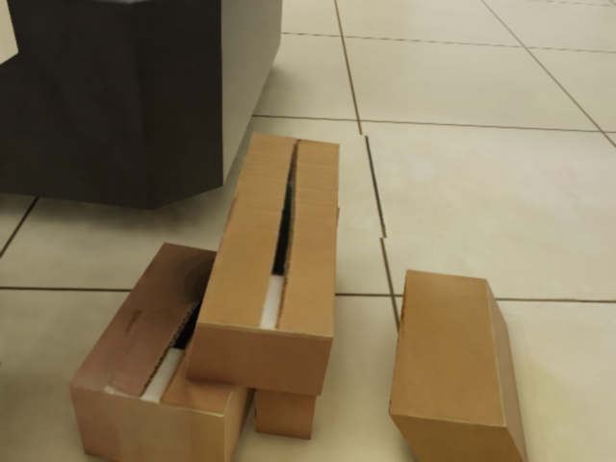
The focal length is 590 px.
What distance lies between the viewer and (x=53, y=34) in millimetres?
508

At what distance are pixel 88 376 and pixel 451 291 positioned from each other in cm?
31.2

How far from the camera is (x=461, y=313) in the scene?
0.507 m

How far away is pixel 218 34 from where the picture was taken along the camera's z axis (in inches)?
21.83

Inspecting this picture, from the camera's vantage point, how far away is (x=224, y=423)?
381 mm

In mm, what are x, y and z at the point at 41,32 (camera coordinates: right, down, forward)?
(-230, -172, 508)

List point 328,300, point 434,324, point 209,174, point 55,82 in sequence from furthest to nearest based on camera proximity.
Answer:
1. point 209,174
2. point 55,82
3. point 434,324
4. point 328,300

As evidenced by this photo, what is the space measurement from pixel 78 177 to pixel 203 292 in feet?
0.729

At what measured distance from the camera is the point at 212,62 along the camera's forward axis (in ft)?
1.857

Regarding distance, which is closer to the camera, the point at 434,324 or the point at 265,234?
the point at 265,234

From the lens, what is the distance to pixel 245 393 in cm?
44.0

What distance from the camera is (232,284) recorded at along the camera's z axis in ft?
1.255

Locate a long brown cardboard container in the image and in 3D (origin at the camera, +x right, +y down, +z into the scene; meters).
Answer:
[285, 329], at (-0.014, 0.060, 0.357)

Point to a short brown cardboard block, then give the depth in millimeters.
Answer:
(444, 415), 420 millimeters

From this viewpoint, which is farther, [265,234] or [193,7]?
[193,7]

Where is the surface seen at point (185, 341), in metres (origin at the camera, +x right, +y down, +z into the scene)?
(-0.088, 0.079, 0.423)

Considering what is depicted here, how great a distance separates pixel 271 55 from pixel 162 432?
69.1 centimetres

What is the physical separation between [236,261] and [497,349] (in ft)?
0.758

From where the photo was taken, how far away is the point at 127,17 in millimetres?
494
